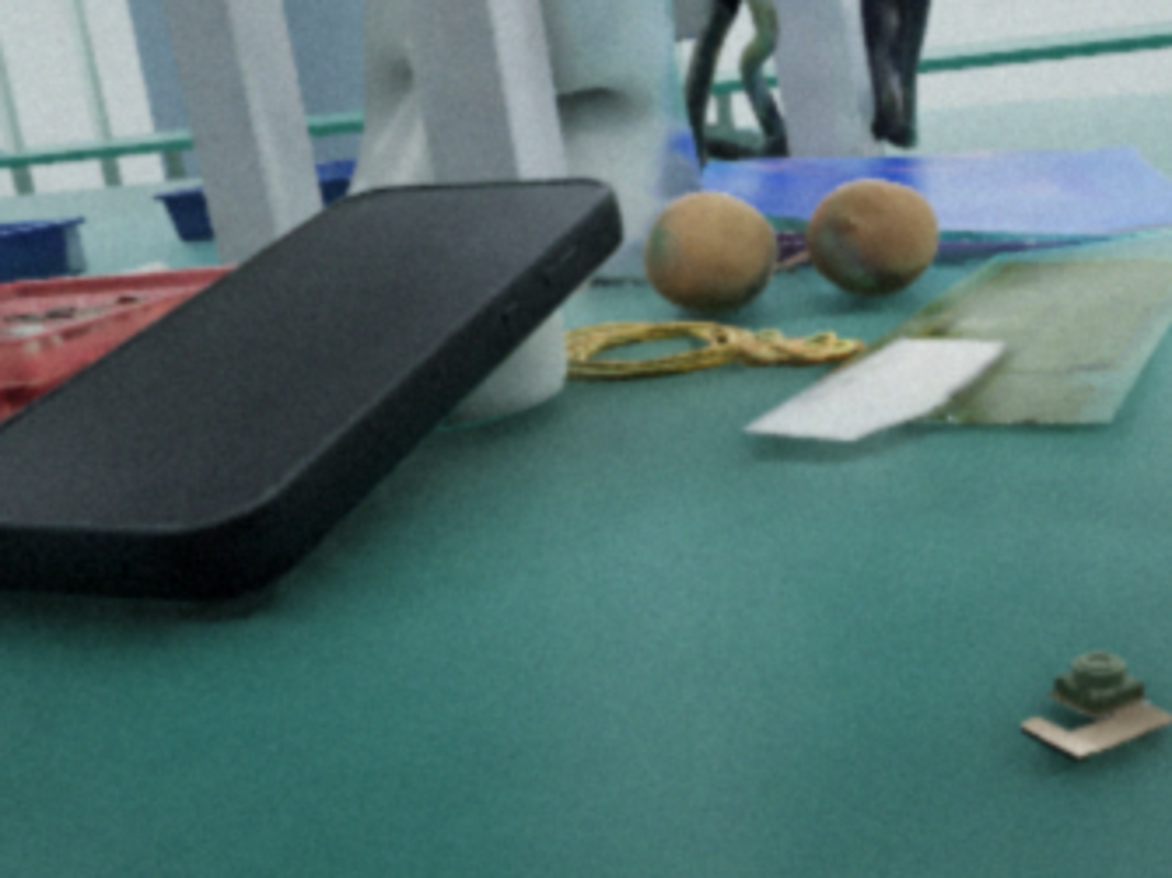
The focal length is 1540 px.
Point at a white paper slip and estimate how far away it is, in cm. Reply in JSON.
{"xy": [911, 383], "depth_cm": 33.4}
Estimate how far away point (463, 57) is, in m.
0.466
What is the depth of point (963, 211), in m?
0.582
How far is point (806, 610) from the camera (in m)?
0.221
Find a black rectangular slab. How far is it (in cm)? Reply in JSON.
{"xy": [103, 459], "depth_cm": 26.3}
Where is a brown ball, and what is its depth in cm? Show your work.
Location: (862, 218)
Edge pixels: (805, 237), (937, 237)
Size in pixels = 937 - 805 = 132 px
Physical size ~ 3.8 cm
Depth = focal length * physical size / size in pixels = 1540 * 3.8 / 132 = 44.3 cm
